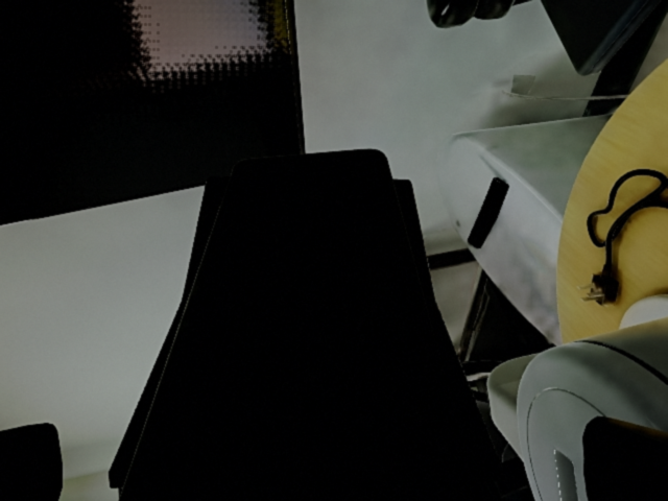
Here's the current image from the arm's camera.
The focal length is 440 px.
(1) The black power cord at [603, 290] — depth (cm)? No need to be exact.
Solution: 48
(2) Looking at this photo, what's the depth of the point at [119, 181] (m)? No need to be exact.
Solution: 0.84
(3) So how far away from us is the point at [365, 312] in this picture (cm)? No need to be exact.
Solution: 8
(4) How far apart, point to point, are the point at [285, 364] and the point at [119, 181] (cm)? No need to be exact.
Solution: 88
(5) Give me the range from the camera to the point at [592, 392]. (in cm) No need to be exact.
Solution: 17
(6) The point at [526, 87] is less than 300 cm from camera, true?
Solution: yes
